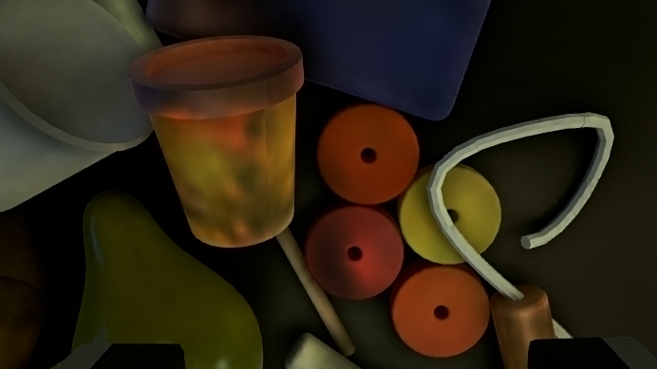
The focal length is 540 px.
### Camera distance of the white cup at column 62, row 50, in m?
0.180

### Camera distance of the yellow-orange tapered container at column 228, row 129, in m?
0.144

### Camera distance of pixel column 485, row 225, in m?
0.191

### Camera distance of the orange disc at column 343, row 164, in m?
0.189

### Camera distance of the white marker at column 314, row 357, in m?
0.203

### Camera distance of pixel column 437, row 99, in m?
0.177

